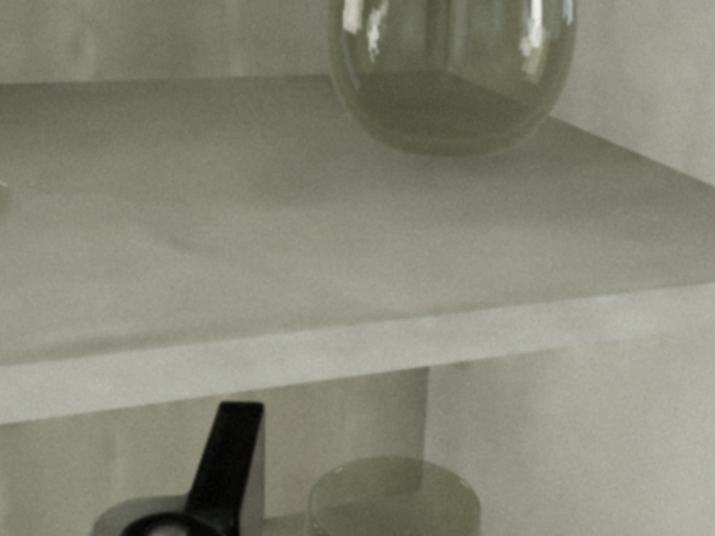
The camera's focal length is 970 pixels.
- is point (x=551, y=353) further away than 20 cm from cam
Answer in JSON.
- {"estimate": true}
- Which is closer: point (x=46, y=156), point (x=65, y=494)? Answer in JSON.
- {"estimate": "point (x=46, y=156)"}
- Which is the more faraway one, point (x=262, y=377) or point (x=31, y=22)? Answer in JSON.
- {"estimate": "point (x=31, y=22)"}
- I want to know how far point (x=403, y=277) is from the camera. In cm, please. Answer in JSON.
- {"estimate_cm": 22.6}
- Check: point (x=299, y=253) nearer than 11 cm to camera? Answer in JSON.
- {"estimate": false}
